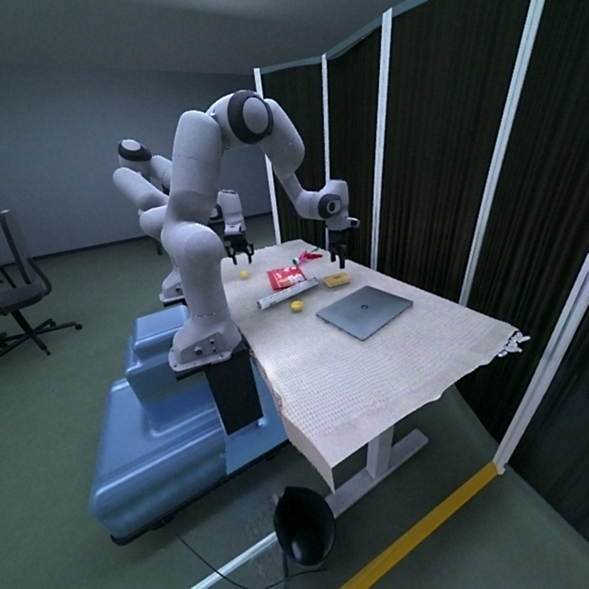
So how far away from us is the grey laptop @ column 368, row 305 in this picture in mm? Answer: The range from the camera to the grey laptop @ column 368, row 305 is 912 millimeters.
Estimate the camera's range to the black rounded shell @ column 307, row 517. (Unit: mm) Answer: Looking through the camera, the black rounded shell @ column 307, row 517 is about 933 millimeters away.
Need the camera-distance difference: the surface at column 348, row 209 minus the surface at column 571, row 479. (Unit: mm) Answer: Relative to the camera, the surface at column 348, row 209 is deeper than the surface at column 571, row 479 by 865 millimeters.
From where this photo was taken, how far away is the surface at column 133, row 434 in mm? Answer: The image puts the surface at column 133, row 434 at a depth of 950 millimeters.
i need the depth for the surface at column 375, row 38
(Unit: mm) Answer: The surface at column 375, row 38 has a depth from the camera of 1129 millimeters.
